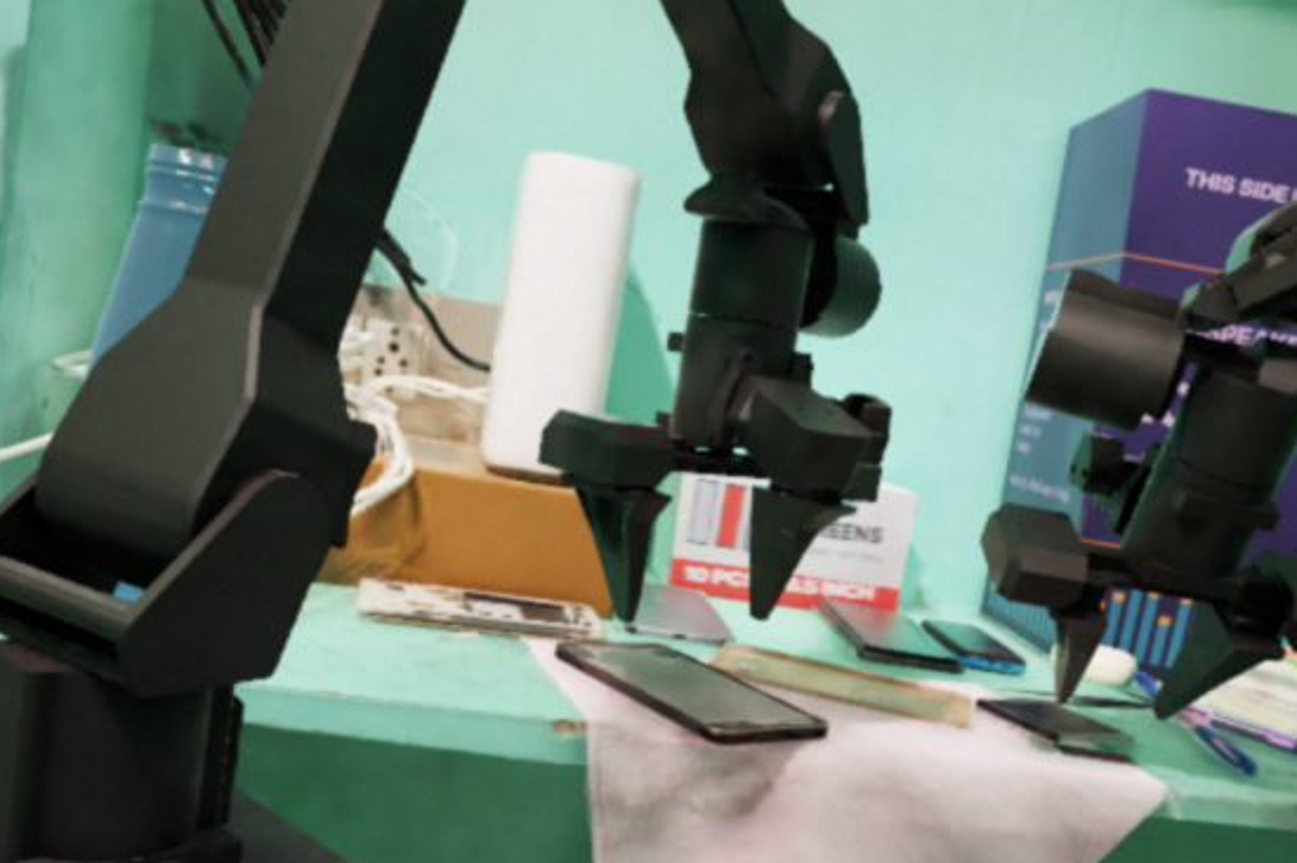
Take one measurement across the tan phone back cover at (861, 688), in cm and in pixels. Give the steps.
Actual span ≈ 15.8 cm
Opposite edges: (712, 654), (971, 713)
Span in pixels = √((971 − 712)² + (713 − 654)²) = 266 px
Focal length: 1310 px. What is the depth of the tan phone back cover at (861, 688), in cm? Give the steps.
Distance = focal length × actual span ÷ span in pixels = 1310 × 15.8 ÷ 266 = 77.8 cm
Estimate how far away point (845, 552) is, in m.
1.032
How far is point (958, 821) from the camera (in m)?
0.666
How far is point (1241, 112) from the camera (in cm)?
92.8
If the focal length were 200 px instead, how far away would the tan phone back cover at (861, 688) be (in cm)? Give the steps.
Distance = focal length × actual span ÷ span in pixels = 200 × 15.8 ÷ 266 = 11.9 cm
